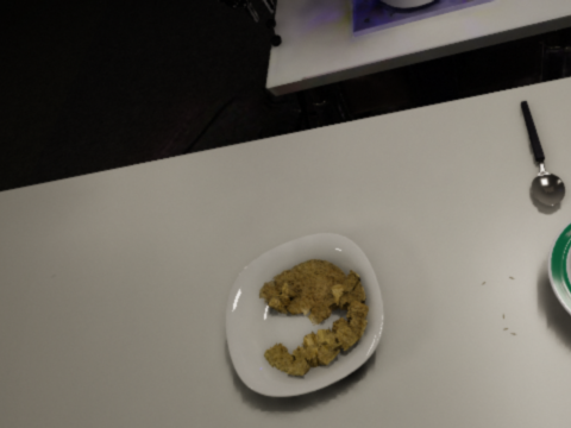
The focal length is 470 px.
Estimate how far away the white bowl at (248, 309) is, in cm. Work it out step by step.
Actual size ≈ 21.2 cm
Opposite edges: (227, 341), (380, 290)
Apparent size = √((380 − 227)² + (341 − 290)²) = 161 px
Depth = focal length × actual size / apparent size = 470 × 21.2 / 161 = 61.9 cm
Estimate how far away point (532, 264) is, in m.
0.587
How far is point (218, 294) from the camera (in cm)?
71.5
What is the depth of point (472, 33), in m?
0.796
